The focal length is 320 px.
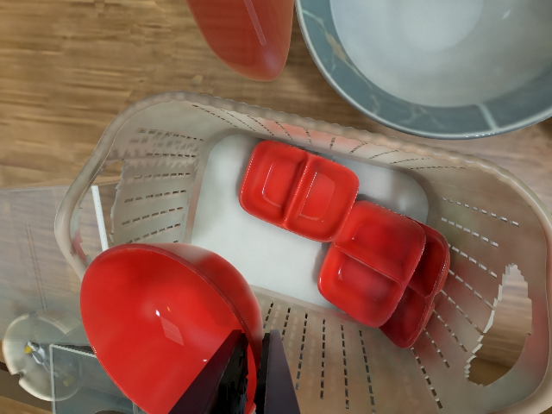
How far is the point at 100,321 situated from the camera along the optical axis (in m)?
0.146

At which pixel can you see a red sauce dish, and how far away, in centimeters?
(365, 280), 25.2 centimeters

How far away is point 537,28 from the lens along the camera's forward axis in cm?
18.6

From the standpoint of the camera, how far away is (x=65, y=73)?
0.286 meters

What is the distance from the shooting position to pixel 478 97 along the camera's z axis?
182 mm

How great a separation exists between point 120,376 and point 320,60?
0.616 ft

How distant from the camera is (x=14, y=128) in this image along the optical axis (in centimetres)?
30.8

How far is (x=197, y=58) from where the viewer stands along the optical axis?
0.260 meters

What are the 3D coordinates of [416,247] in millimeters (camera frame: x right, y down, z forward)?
(98, 28, 223)

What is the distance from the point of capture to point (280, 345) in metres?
0.103

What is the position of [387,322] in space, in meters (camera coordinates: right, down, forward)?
(0.084, 0.086, 0.239)

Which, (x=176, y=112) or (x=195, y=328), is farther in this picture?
(x=176, y=112)

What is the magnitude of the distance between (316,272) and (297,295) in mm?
28

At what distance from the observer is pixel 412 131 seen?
0.565ft

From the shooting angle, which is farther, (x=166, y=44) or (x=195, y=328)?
(x=166, y=44)

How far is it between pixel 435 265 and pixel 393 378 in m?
0.080

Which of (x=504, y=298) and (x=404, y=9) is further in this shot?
(x=504, y=298)

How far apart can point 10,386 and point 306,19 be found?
47.9 centimetres
